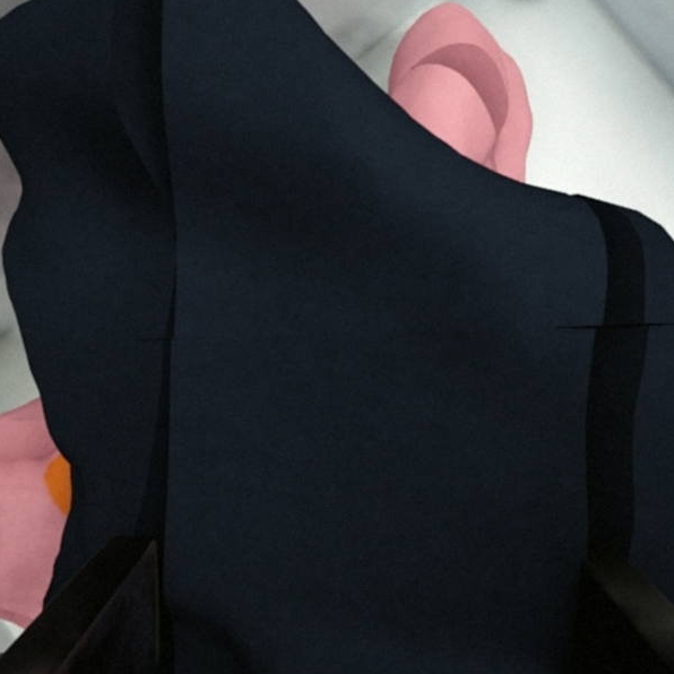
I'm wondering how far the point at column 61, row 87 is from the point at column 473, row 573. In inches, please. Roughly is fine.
4 inches
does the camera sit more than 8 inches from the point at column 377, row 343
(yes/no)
no
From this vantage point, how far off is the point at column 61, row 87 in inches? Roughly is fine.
4 inches.
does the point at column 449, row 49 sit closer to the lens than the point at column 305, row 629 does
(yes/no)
no
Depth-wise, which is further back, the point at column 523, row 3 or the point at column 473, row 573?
The farther one is the point at column 523, row 3.
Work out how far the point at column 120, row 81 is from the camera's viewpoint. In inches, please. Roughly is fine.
Somewhere near 4 inches.
